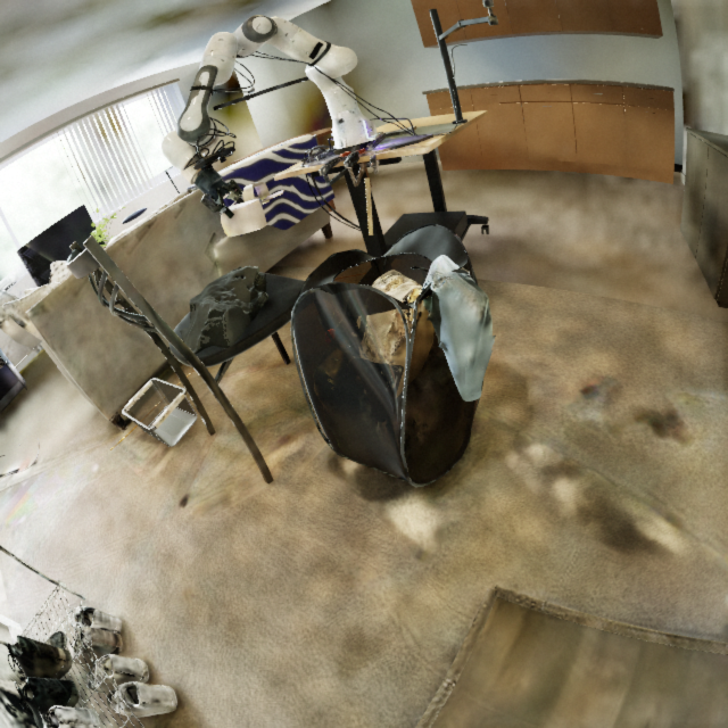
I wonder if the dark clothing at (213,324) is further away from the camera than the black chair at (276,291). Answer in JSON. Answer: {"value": false}
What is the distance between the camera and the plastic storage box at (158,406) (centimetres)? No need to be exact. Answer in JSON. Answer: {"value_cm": 161}
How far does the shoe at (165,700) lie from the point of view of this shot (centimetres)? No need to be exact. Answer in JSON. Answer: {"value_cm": 59}
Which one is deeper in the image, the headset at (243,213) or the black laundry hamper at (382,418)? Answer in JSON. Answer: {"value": "headset"}
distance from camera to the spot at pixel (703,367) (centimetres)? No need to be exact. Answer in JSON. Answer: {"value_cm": 97}
